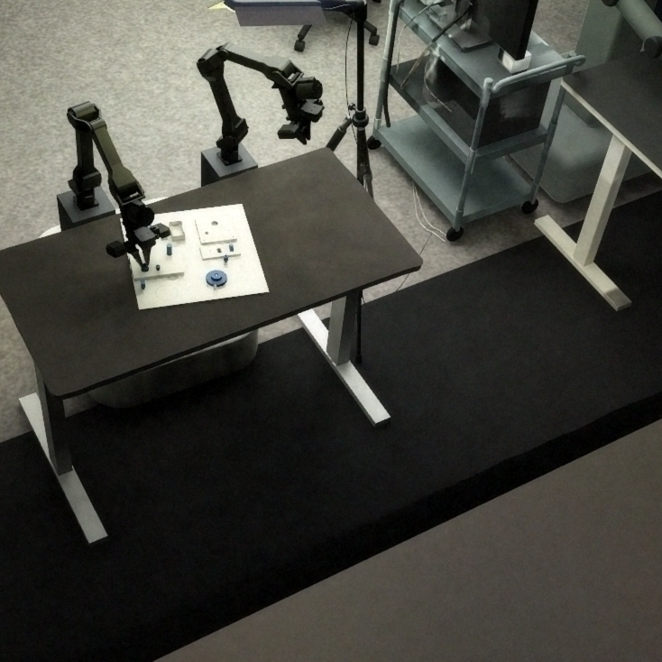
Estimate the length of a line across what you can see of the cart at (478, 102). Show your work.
True size ≈ 75.7 cm
Edge pixels: (378, 91), (560, 112)
Size in pixels = √((560 − 378)² + (112 − 91)²) = 183 px
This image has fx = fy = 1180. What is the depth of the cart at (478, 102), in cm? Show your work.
Distance from the camera = focal length × true size / size in pixels = 1180 × 75.7 / 183 = 488.1 cm
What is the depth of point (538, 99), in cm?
445.8
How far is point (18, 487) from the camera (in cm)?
386.5
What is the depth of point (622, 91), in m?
4.29
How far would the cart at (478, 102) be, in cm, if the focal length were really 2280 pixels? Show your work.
Distance from the camera = focal length × true size / size in pixels = 2280 × 75.7 / 183 = 943.1 cm
